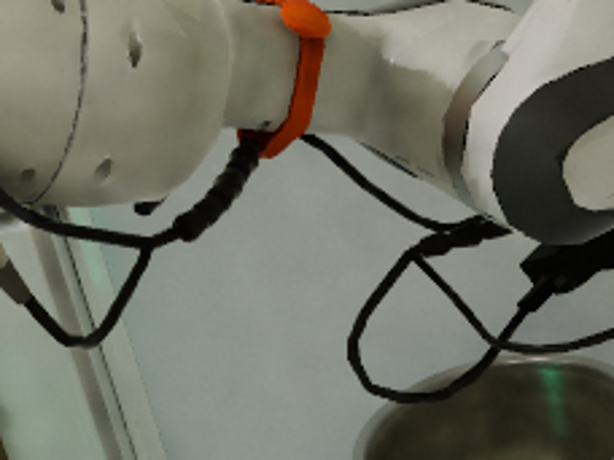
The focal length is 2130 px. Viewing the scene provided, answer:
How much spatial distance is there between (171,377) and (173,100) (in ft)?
2.002

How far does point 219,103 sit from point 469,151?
0.146 meters

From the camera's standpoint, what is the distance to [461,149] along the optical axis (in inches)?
39.36

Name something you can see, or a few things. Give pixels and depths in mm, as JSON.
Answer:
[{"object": "steel mixing bowl", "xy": [534, 447], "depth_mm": 1334}]

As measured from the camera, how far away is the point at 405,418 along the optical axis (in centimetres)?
131.0

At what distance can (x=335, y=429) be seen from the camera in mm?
1472

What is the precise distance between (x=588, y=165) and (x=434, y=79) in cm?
9.7

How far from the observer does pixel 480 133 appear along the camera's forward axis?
98.7 centimetres

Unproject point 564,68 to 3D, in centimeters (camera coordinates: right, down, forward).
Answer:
(11.8, -7.4, 97.7)

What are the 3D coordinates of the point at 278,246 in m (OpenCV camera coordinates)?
(-0.019, 0.011, 1.414)

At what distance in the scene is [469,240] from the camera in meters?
1.099

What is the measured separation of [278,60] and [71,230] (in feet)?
0.540

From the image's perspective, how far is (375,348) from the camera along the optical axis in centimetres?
144.2

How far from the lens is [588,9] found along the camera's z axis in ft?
3.224

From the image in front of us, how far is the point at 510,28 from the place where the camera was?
1.032 metres
